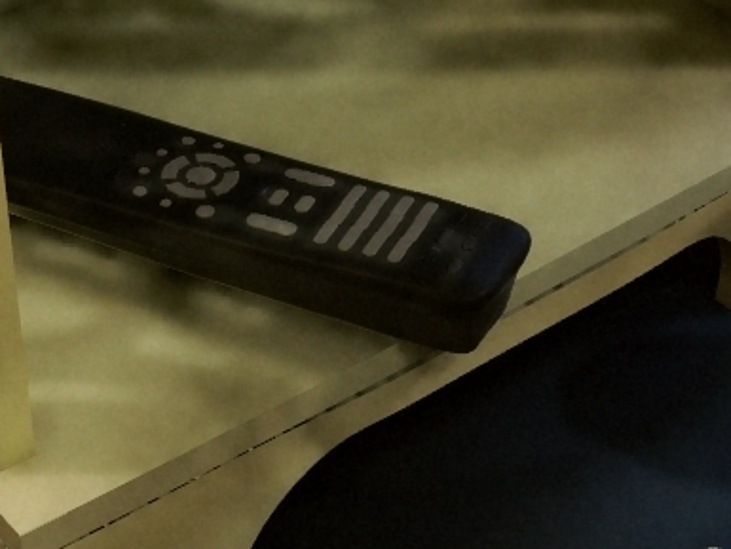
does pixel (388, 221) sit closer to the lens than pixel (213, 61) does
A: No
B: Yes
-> B
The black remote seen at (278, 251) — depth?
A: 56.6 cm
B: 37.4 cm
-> A
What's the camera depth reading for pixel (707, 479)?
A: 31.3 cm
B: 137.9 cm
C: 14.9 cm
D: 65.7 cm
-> D
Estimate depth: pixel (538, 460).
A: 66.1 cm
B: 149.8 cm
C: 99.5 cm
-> A
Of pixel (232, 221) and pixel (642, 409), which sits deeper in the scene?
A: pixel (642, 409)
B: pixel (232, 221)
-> A
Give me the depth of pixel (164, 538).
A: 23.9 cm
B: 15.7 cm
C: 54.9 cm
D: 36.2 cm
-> C
